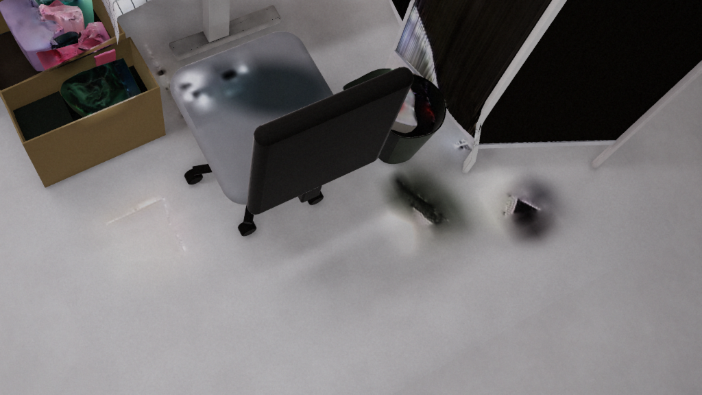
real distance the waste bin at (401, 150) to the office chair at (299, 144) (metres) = 0.90
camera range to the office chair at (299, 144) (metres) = 1.77
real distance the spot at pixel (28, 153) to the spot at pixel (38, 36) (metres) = 0.37
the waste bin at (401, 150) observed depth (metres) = 2.63
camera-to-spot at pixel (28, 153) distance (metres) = 2.32
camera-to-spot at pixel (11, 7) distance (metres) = 2.42
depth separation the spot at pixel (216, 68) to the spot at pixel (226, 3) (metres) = 0.35
